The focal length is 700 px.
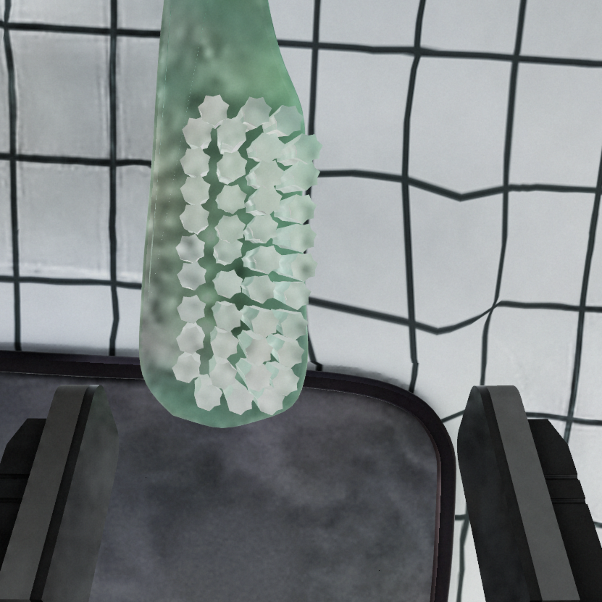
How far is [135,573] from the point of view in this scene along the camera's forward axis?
296 millimetres

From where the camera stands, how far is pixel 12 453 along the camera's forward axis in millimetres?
113

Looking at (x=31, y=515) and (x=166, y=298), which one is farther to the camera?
(x=166, y=298)

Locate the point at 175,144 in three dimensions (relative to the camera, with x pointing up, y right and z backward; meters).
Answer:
(0.030, -0.024, -0.133)

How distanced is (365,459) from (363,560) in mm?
46

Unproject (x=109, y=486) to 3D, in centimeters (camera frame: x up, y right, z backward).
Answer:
(-3.4, -3.5, -12.7)

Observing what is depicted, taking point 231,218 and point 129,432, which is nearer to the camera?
point 231,218

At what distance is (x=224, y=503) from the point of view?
0.952 feet

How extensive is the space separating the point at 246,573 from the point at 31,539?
0.708 ft

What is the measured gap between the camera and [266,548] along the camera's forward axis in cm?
29.5

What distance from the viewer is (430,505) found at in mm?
293

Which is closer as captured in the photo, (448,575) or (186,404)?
(186,404)

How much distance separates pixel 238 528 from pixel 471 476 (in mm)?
190

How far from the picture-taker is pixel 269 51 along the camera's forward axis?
129 mm

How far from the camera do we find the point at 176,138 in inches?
5.21

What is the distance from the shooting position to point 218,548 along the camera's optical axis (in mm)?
295

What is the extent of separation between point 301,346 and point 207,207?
0.113 feet
